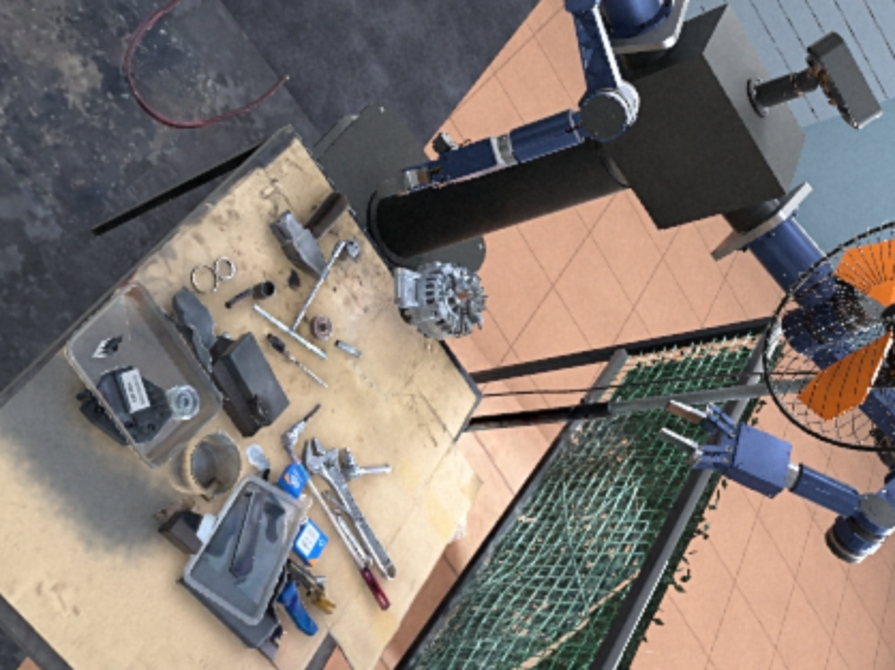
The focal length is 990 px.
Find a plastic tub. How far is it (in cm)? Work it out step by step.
Pixel: (129, 309)
Endpoints: (97, 310), (190, 439)
Span in the image = √((190 − 97)² + (439 − 310)²) = 159 px
Real span ≈ 22.0 cm
Distance from the camera = focal length × real span ÷ span in the image = 990 × 22.0 ÷ 159 = 137.0 cm
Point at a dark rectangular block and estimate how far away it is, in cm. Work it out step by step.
Pixel: (245, 373)
Endpoints: (218, 336), (267, 425)
Span in the image = √((267 − 218)² + (425 − 336)²) = 102 px
Real span ≈ 15.0 cm
Distance from the camera = focal length × real span ÷ span in the image = 990 × 15.0 ÷ 102 = 145.6 cm
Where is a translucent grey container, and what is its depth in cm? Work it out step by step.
Pixel: (221, 465)
Endpoints: (167, 476), (240, 458)
Span in the image = √((240 − 167)² + (476 − 458)²) = 75 px
Real span ≈ 10.3 cm
Distance from the camera = focal length × real span ÷ span in the image = 990 × 10.3 ÷ 75 = 136.0 cm
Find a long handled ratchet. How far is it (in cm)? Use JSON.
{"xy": [373, 581], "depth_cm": 154.6}
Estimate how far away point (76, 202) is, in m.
2.14
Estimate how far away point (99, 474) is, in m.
1.31
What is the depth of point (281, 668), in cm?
141.7
